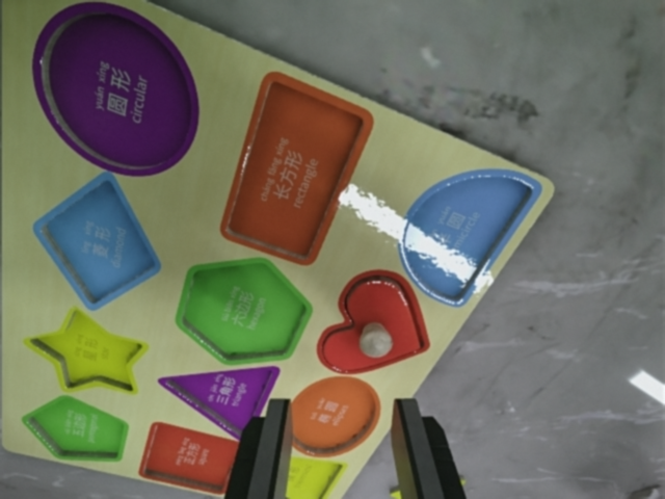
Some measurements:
Q1. How far must I translate sideways so my jaws align with pixel (540, 66) (cm)?
A1. Estimate: 6.3 cm to the right.

Q2. For the fingers to point straight at pixel (148, 273), how much horizontal and vertical travel is needed (cm)?
A2. I'd say 7.5 cm to the left and 3.6 cm up.

Q3. Question for the scene: gripper goes 3 cm ahead in its facing direction — is pixel (540, 66) still beyond it? Write 1 for yes and 0 for no.
A3. 1

Q4. Gripper aimed at pixel (182, 411), within 4.5 cm? Write 1 for yes and 0 for no.
A4. 0

Q5. Give the along-axis distance from the fingertip plane to pixel (182, 411). (in cm)
A5. About 4.3 cm.

